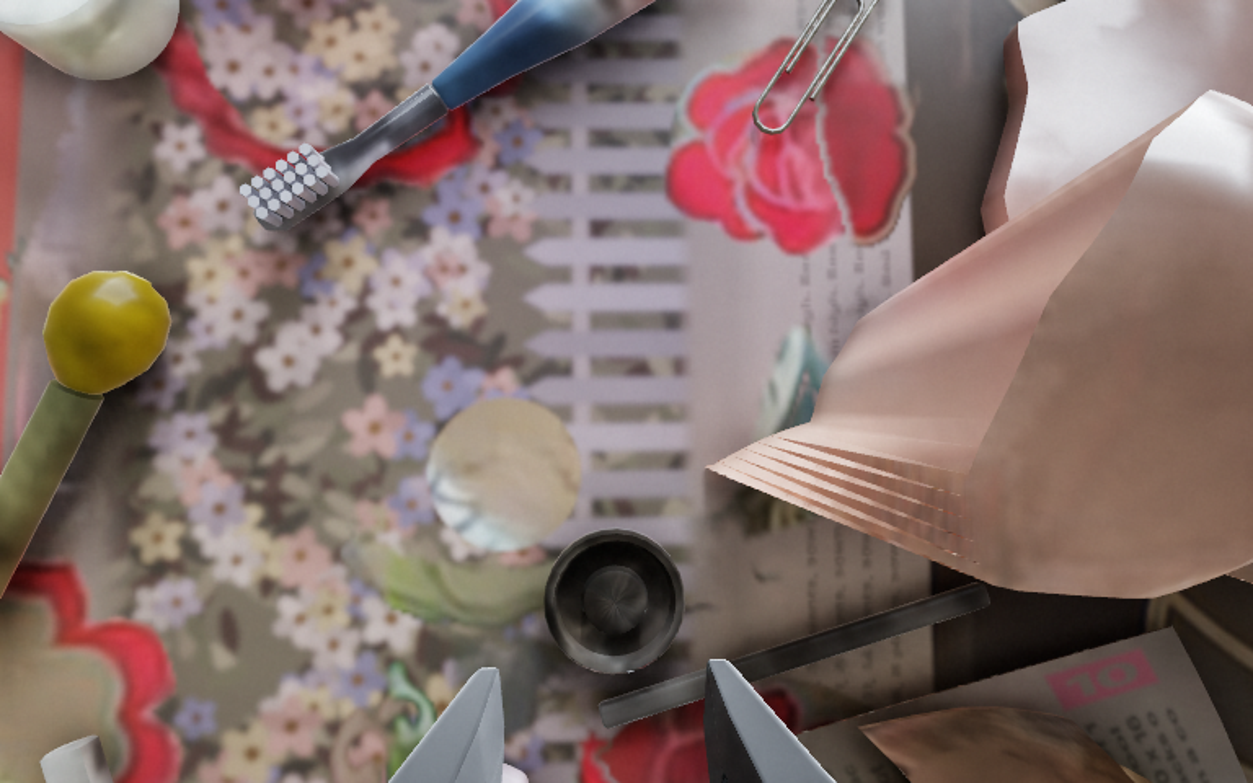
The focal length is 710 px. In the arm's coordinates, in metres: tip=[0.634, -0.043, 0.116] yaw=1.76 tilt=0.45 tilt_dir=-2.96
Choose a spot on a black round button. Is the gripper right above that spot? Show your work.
Black round button: at (597, 594)
Spot straight below the gripper: (602, 641)
Offset right in the picture ≈ 0.000 m
Offset up in the picture ≈ 0.009 m
Picture right, in the arm's axes = (cos(yaw), sin(yaw)) = (cos(1.76), sin(1.76)) = (-0.188, 0.982)
Picture up, in the arm's axes = (-sin(yaw), cos(yaw)) = (-0.982, -0.188)
Move = offset right × picture right + offset up × picture up = 0.000 × (-0.188, 0.982) + 0.009 × (-0.982, -0.188) = (-0.009, -0.002) m
New position = tip + move = (0.634, -0.043) + (-0.009, -0.002) = (0.625, -0.045) m
Length of the move = √((-0.009)² + (-0.002)²) = 0.009 m
Lined up (within 0.02 m)? 0.009 < 0.02, so yes
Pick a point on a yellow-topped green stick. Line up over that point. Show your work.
Yellow-topped green stick: at (103, 356)
Spot straight below the gripper: (602, 641)
Offset right in the picture ≈ -0.084 m
Offset up in the picture ≈ 0.054 m
Picture right, in the arm's axes = (cos(yaw), sin(yaw)) = (cos(1.76), sin(1.76)) = (-0.188, 0.982)
Picture up, in the arm's axes = (-sin(yaw), cos(yaw)) = (-0.982, -0.188)
Move = offset right × picture right + offset up × picture up = -0.084 × (-0.188, 0.982) + 0.054 × (-0.982, -0.188) = (-0.037, -0.093) m
New position = tip + move = (0.634, -0.043) + (-0.037, -0.093) = (0.597, -0.136) m
Length of the move = √((-0.037)² + (-0.093)²) = 0.100 m
Lined up already (within 0.02 m)? 0.100 ≥ 0.02, so no
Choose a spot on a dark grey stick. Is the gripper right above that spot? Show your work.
Dark grey stick: at (827, 645)
Spot straight below the gripper: (602, 641)
Offset right in the picture ≈ 0.043 m
Offset up in the picture ≈ -0.003 m
Picture right, in the arm's axes = (cos(yaw), sin(yaw)) = (cos(1.76), sin(1.76)) = (-0.188, 0.982)
Picture up, in the arm's axes = (-sin(yaw), cos(yaw)) = (-0.982, -0.188)
Move = offset right × picture right + offset up × picture up = 0.043 × (-0.188, 0.982) + (-0.003) × (-0.982, -0.188) = (-0.005, 0.043) m
New position = tip + move = (0.634, -0.043) + (-0.005, 0.043) = (0.629, 0.000) m
Length of the move = √((-0.005)² + 0.043²) = 0.043 m
Lined up (within 0.02 m)? 0.043 ≥ 0.02, so no
